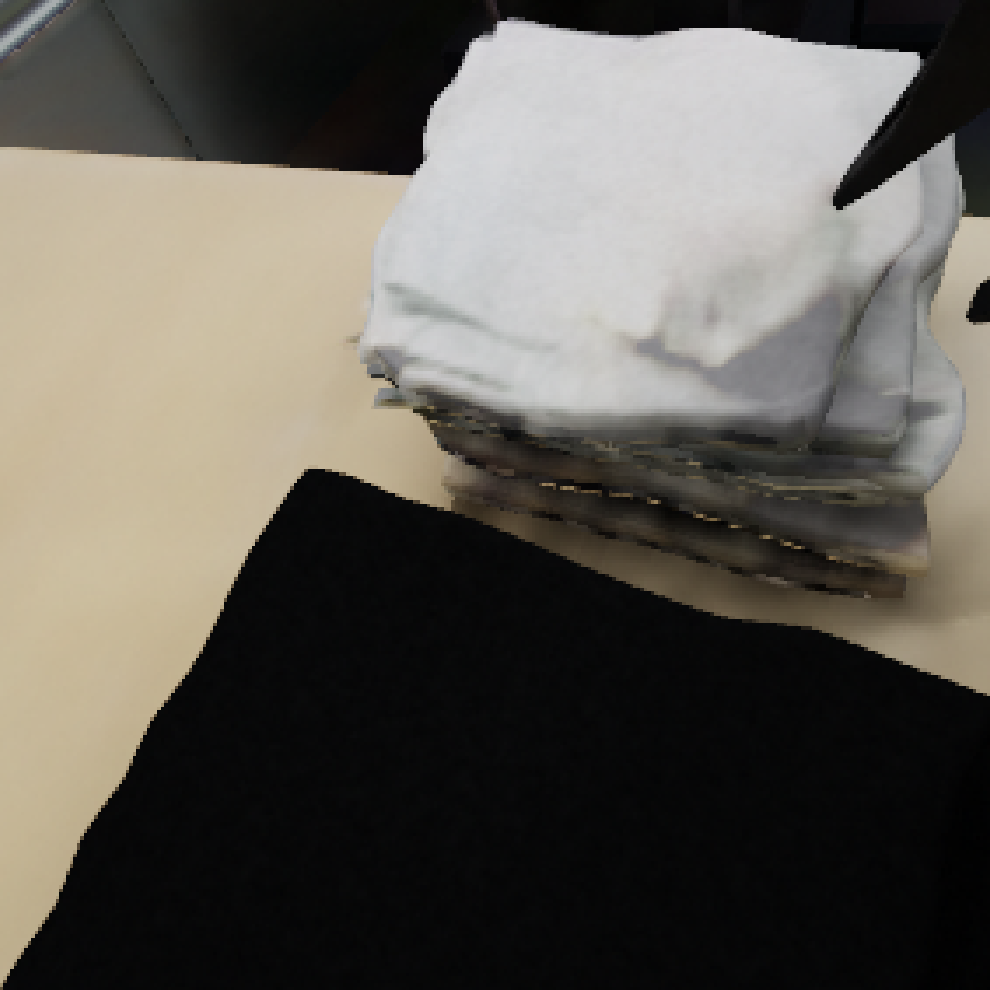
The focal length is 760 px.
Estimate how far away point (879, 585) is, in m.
0.248
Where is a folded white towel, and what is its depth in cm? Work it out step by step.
Position in the image: (554, 229)
Edges: (385, 220), (905, 249)
Size in pixels = √((905 - 385)² + (249 - 220)²) = 521 px
Actual size ≈ 15.9 cm
Distance from the camera = focal length × actual size / size in pixels = 760 × 15.9 / 521 = 23.2 cm
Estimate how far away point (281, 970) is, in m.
0.151
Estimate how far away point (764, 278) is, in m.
0.219
